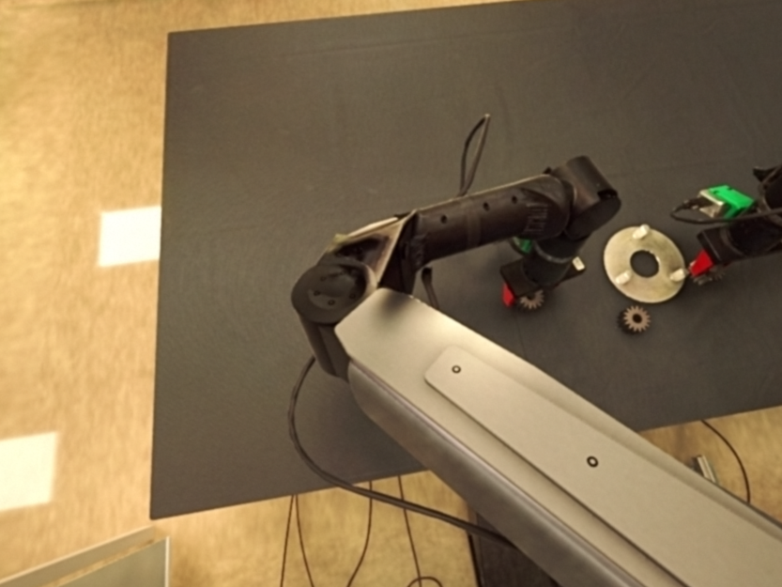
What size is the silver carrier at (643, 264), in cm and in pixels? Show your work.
Physical size: about 13.7 cm
Endpoints: (613, 235), (674, 295)
Size in pixels = sqrt((674 - 613)^2 + (295 - 235)^2) = 86 px
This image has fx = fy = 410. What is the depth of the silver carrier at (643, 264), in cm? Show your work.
Distance from the camera = focal length * physical size / size in pixels = 410 * 13.7 / 86 = 65.3 cm
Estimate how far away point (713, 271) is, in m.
0.619
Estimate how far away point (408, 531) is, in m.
1.357
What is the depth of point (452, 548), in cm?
135.3
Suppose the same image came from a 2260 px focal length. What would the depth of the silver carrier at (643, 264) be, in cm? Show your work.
Distance from the camera = focal length * physical size / size in pixels = 2260 * 13.7 / 86 = 360.0 cm
